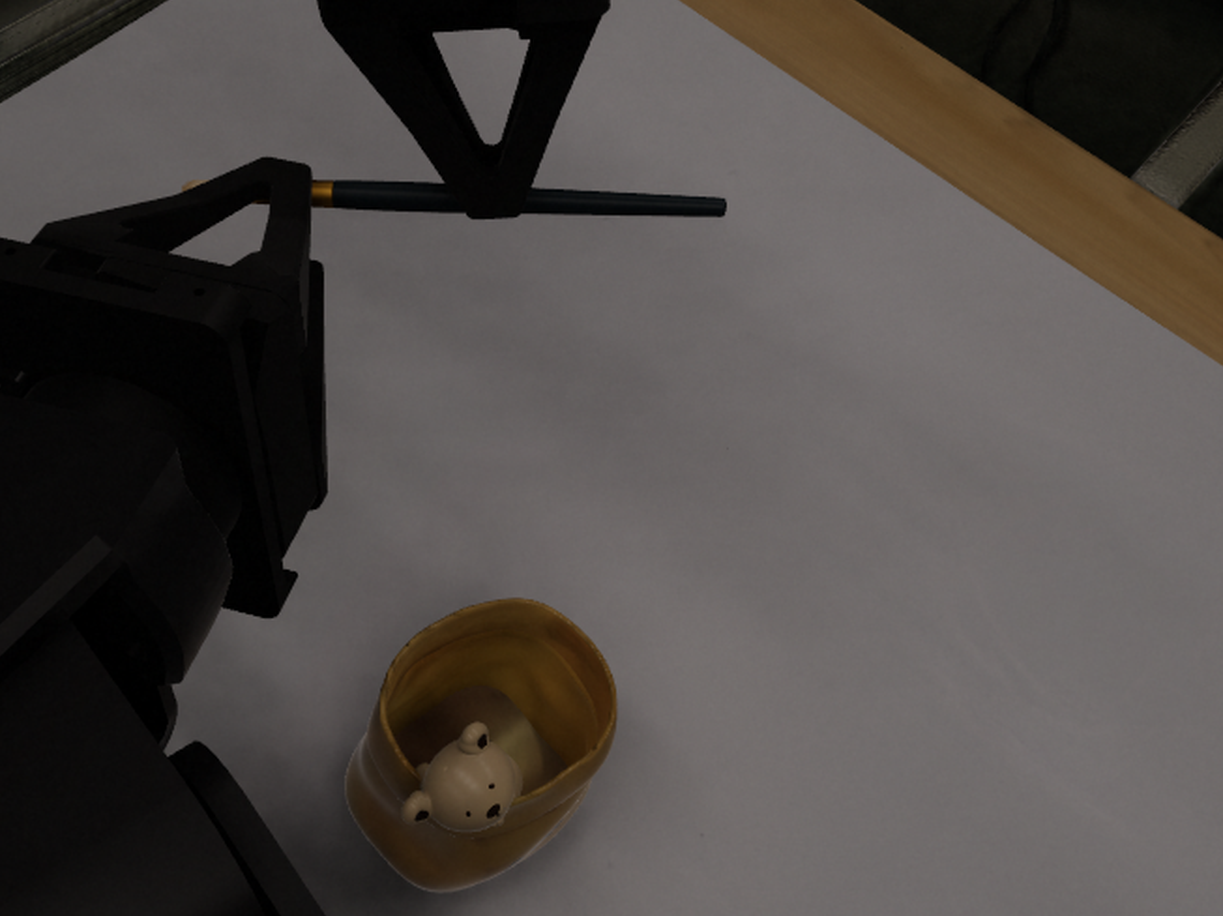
How wide is the mustard yellow holder where the fingers would close on it? No need to be exact. -> 10cm
How far away from the viewer does the makeup brush located at (555, 205) sit? No need to be exact. -> 39cm
What is the distance between the camera and the mustard yellow holder? No need to be exact. -> 51cm
